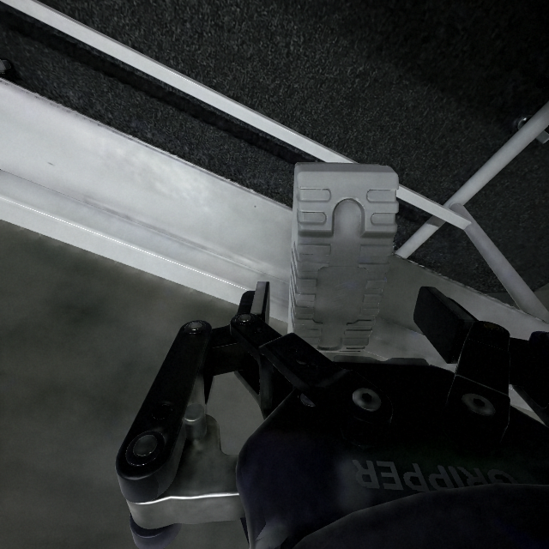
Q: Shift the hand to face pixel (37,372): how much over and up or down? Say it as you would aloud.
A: left by three hundred sixty-eight millimetres; down by one hundred ninety-nine millimetres
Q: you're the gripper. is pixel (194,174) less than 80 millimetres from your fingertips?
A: no
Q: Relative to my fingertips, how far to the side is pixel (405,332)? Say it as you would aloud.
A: right by eighty-nine millimetres
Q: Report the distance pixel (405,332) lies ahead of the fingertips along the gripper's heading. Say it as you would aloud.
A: eighty-nine millimetres
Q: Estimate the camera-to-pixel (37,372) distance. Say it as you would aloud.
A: three hundred eighty-four millimetres
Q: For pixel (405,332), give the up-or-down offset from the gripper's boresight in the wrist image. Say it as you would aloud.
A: down by eighty-seven millimetres
